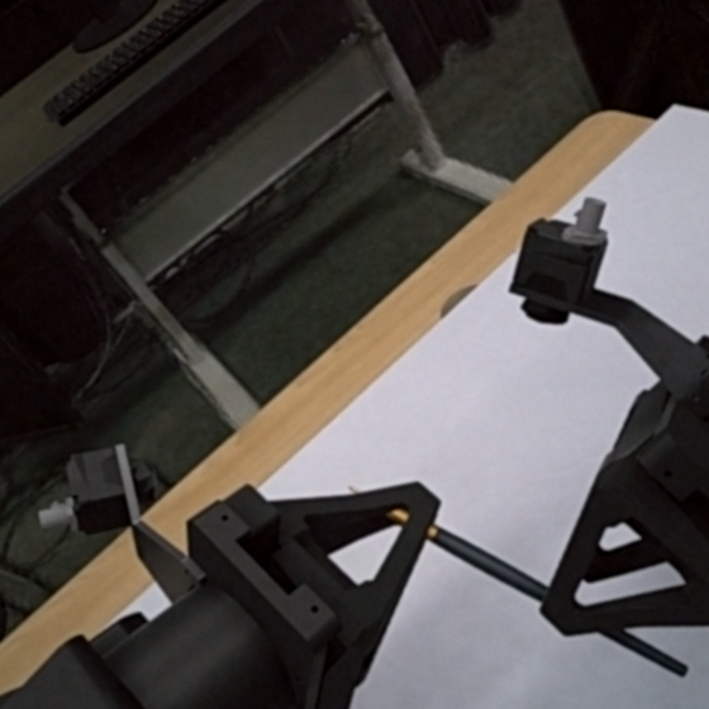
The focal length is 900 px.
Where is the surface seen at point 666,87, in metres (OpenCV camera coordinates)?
(0.585, -0.499, 1.700)

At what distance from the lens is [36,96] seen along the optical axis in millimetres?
1702

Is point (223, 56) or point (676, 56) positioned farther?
point (676, 56)

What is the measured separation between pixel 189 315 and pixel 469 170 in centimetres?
79.0

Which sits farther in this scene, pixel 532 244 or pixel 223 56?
pixel 223 56

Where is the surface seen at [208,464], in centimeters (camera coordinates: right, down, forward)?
(-12.6, 9.4, 77.7)

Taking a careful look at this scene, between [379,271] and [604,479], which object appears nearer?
[604,479]

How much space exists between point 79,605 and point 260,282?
1567 mm

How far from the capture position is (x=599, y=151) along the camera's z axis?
0.820m

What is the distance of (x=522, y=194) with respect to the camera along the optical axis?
0.830m

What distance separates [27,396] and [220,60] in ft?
3.466

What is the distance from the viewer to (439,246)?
2003 mm

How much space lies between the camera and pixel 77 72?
168.0 cm

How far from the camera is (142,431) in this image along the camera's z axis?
2052 mm

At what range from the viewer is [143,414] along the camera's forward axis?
2094mm

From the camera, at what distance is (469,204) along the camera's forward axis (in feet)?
6.759

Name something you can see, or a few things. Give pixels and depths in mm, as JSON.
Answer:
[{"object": "makeup brush", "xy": [464, 555], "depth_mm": 364}]

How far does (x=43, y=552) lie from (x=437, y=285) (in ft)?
4.666
